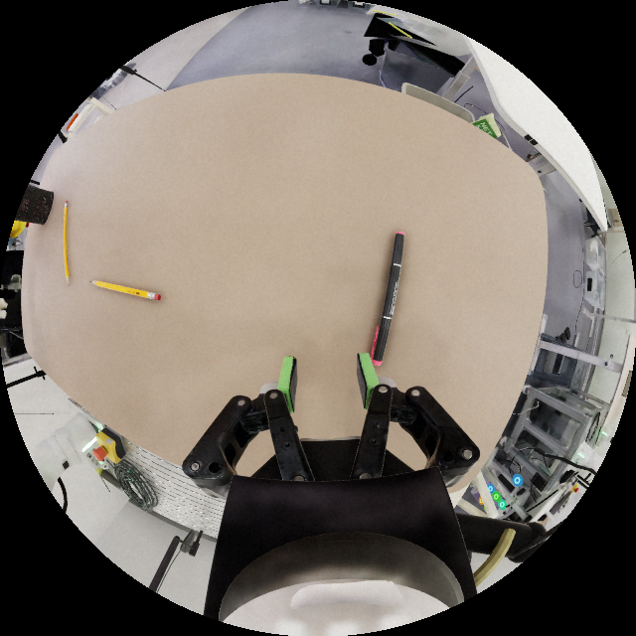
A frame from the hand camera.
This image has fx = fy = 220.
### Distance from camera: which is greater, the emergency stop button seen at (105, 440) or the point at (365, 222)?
emergency stop button seen at (105, 440)

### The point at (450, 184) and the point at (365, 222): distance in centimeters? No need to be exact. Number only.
13

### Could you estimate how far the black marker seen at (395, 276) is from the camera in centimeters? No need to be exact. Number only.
20

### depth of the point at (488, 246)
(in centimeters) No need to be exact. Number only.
20

